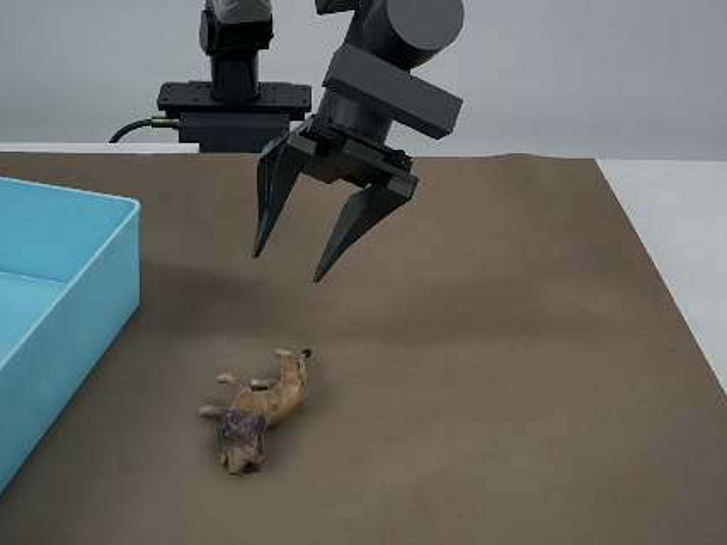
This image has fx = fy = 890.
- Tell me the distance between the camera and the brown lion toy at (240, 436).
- It's roughly 64.5 cm from the lens.
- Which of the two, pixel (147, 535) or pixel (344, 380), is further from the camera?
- pixel (344, 380)
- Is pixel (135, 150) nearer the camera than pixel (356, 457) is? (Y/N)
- N.
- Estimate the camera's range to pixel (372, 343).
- About 78.3 cm from the camera.
